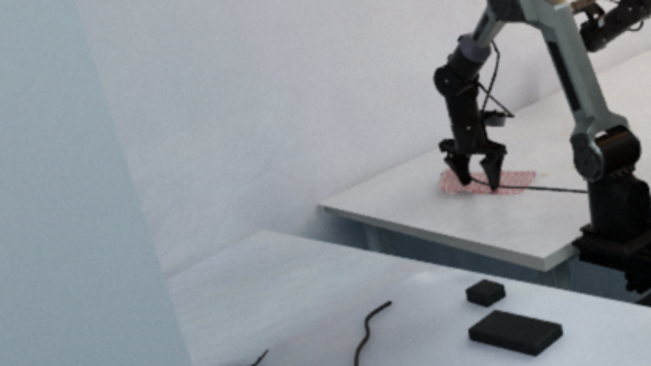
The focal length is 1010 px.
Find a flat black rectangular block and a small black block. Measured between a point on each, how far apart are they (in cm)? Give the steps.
Flat black rectangular block: at (548, 332), depth: about 134.0 cm
Small black block: at (483, 295), depth: about 147.2 cm
Difference across the image: about 9.0 cm
Depth difference = 147.2 - 134.0 = 13.2 cm
Total distance = sqrt(difference across the image^2 + depth difference^2) = sqrt(9.0^2 + 13.2^2) = 16.0 cm
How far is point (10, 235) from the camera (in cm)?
83.0
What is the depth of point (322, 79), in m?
1.99
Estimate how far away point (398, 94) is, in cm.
211.6
